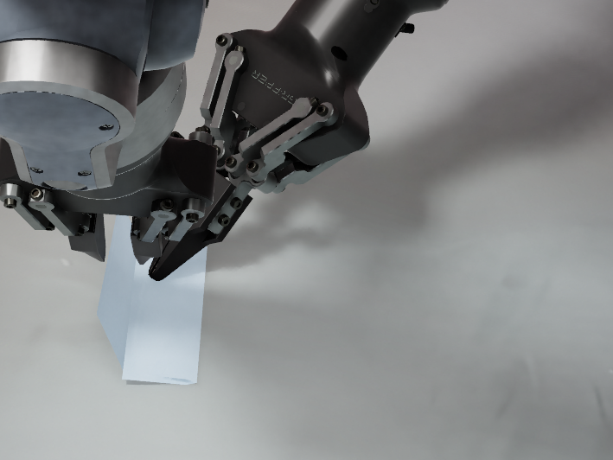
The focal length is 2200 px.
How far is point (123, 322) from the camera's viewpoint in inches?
40.52

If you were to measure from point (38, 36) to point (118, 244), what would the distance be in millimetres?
349

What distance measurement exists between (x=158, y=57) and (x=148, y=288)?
1.072 feet

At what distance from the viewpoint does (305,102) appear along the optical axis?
103.0cm

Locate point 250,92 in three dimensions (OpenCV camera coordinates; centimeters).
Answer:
(-2.7, -6.6, 105.8)

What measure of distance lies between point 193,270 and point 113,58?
1.192ft

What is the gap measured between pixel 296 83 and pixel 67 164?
0.957ft

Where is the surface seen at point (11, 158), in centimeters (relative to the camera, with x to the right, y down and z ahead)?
(-12.4, -3.0, 92.4)

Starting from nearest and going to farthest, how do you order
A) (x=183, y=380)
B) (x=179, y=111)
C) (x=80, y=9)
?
(x=80, y=9), (x=179, y=111), (x=183, y=380)

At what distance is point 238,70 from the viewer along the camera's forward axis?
3.479 feet

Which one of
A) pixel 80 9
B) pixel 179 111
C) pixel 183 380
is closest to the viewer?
pixel 80 9

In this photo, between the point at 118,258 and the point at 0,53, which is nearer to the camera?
the point at 0,53

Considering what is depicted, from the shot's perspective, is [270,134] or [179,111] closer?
[179,111]

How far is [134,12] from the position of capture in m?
0.718

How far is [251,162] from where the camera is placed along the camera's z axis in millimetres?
1039

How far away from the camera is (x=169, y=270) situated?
3.487ft

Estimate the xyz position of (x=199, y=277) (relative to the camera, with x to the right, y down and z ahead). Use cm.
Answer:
(-5.2, 2.3, 107.4)

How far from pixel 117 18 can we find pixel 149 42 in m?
0.023

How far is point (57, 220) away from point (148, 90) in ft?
0.552

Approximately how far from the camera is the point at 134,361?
1.014 m

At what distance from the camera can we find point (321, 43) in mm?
1035

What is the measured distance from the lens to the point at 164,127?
0.835 meters

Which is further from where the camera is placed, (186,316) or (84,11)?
(186,316)
